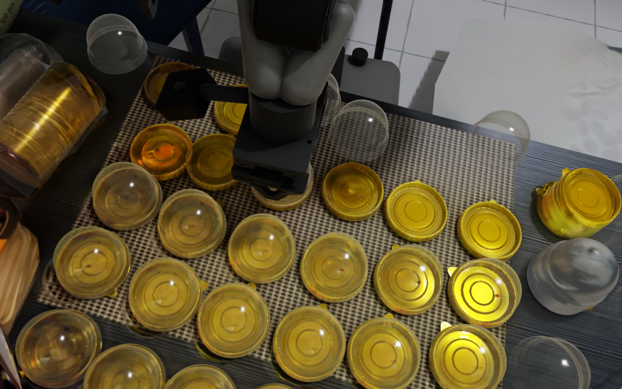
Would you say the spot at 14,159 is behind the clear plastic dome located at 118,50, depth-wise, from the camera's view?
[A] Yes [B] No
B
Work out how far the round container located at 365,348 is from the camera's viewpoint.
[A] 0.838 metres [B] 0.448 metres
B
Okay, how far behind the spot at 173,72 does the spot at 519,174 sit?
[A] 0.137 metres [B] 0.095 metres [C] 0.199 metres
A
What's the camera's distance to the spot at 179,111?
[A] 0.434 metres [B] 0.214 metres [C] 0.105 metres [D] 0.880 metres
A
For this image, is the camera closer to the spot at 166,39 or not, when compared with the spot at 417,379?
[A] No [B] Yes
A
